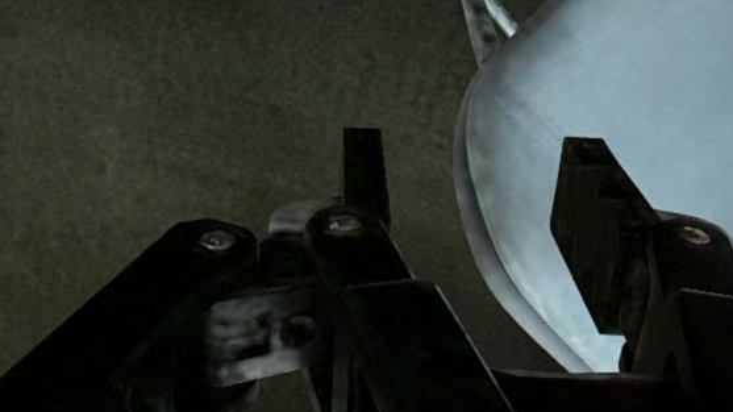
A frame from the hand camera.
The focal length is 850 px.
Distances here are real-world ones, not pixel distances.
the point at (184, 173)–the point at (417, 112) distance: 333 millimeters.
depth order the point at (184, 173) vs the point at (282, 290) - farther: The point at (184, 173).
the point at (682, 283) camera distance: 115 millimeters.
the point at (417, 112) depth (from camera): 1073 millimeters.
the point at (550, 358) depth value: 1197 millimeters.
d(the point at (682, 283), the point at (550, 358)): 1120 millimeters.
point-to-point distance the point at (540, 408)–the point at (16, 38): 1148 millimeters.
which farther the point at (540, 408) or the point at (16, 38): The point at (16, 38).
